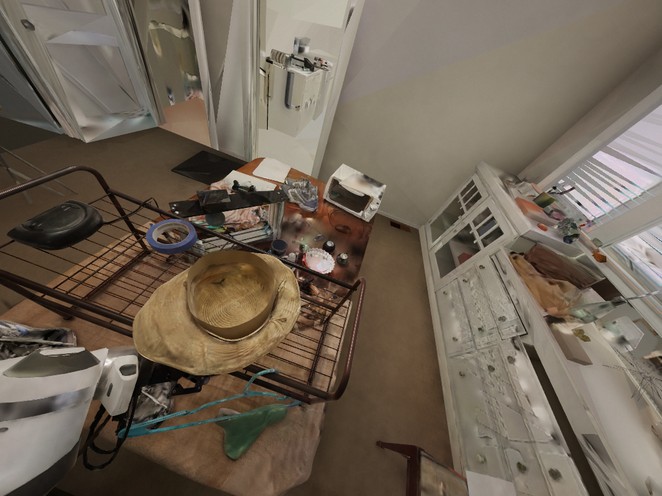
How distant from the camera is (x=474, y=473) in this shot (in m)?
0.930

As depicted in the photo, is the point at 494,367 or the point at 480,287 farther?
the point at 480,287

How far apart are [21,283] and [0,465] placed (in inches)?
13.57

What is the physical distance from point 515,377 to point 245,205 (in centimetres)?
163.3

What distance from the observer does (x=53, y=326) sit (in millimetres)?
603

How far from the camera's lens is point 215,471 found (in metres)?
0.518

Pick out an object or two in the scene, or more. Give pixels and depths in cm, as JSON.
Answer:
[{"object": "dark brown wire rack", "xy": [12, 284], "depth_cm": 47.4}, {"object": "wooden chair", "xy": [419, 476], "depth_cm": 87.9}, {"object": "black clock radio", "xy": [55, 221], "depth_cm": 44.6}, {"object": "drawer", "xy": [475, 425], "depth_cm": 127.4}, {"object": "cupboard door", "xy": [486, 247], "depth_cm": 167.7}, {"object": "blue plastic hanger", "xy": [133, 429], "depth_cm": 38.1}]

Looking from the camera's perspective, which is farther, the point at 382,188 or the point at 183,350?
the point at 382,188

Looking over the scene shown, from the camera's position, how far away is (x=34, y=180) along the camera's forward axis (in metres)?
0.444

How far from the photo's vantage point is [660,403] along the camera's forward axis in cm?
95.7

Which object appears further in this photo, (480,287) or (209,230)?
(480,287)

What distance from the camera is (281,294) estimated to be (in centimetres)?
42.5

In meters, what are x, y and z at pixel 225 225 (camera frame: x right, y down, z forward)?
(-0.537, -0.113, 1.005)

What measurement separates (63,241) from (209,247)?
0.428 meters

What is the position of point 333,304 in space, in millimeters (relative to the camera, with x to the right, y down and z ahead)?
(10, 259, 905)

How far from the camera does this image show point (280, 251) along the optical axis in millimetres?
915

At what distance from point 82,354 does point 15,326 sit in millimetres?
539

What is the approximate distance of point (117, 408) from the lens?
337 mm
